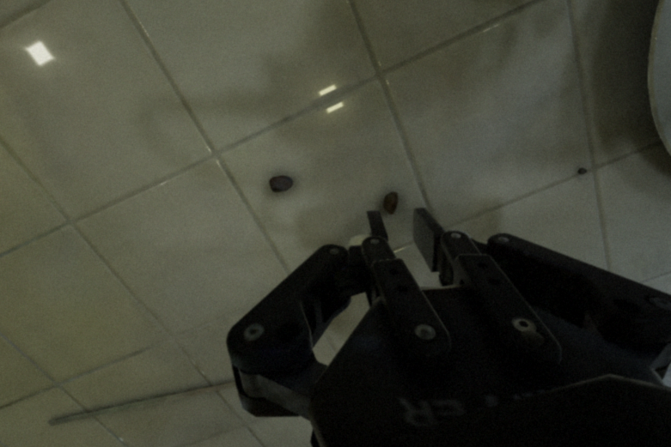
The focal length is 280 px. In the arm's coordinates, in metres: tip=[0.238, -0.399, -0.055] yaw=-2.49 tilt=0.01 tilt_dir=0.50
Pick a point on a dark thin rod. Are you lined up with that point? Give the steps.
Dark thin rod: at (69, 419)
Spot straight below the gripper: (389, 212)
Offset right in the picture: about -0.280 m
Offset up in the picture: about -0.173 m
Picture right, in the arm's axes = (cos(yaw), sin(yaw)) = (cos(-2.49), sin(-2.49)) = (-0.795, -0.606)
Picture up, in the arm's axes = (-sin(yaw), cos(yaw)) = (0.606, -0.795)
Move = offset right * picture right + offset up * picture up = -0.280 * (-0.795, -0.606) + (-0.173) * (0.606, -0.795) = (0.118, 0.307) m
Target = tip + move = (0.238, -0.399) + (0.118, 0.307) = (0.356, -0.092) m
Length of the move = sqrt(0.118^2 + 0.307^2) = 0.329 m
Lined up (within 0.02 m)? 0.329 >= 0.02, so no
